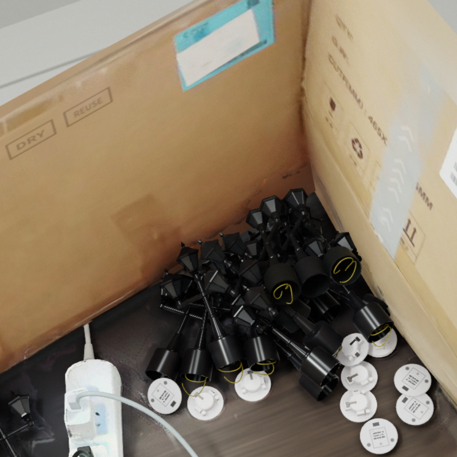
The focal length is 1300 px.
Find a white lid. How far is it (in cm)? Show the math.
Position in the image: (207, 410)
Opposite edges: (187, 403), (223, 403)
Apparent span = 223 - 187 = 36 px
True span ~ 3.9 cm
Depth = focal length * true span / apparent span = 1300 * 3.9 / 36 = 140.8 cm
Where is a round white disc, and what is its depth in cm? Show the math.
Position in the image: (374, 434)
Opposite edges: (360, 436), (398, 436)
Apparent span = 398 - 360 = 38 px
True span ~ 3.9 cm
Depth = focal length * true span / apparent span = 1300 * 3.9 / 38 = 133.4 cm
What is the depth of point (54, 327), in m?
1.40
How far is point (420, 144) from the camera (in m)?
1.11
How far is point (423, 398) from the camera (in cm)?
135.8
